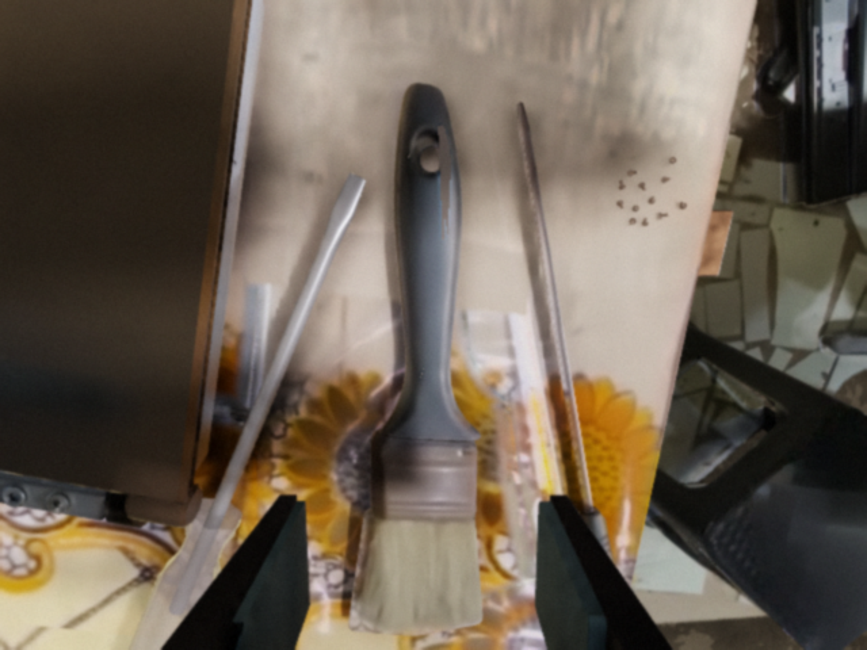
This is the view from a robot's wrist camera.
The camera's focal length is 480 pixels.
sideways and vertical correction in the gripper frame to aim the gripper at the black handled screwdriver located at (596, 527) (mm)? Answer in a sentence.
In gripper coordinates, pointing the fingers straight at the black handled screwdriver located at (596, 527) calls for a shift of 64 millimetres right and 29 millimetres down.
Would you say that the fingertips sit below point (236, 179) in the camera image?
Yes.
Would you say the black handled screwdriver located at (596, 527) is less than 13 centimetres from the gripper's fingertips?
yes
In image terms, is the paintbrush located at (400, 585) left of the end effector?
yes
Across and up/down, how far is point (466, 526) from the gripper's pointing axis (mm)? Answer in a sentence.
To line the gripper up with point (466, 526) in its own frame, it should move 15 millimetres right and 28 millimetres down.
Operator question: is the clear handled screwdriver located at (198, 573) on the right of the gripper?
no
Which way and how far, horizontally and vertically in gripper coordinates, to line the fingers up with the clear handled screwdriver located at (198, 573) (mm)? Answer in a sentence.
To line the gripper up with the clear handled screwdriver located at (198, 573) in its own frame, it should move 84 millimetres left and 43 millimetres down.
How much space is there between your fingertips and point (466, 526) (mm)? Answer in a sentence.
From the fingertips, the distance to point (466, 526) comes to 66 millimetres.
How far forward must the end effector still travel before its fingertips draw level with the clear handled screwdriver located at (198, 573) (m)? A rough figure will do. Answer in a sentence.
Along the tool axis, the clear handled screwdriver located at (198, 573) sits beyond the tool tip by 0.05 metres.
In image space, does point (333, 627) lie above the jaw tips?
No.
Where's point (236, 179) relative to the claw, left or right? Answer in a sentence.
From the hand's current position, point (236, 179) is to the left.
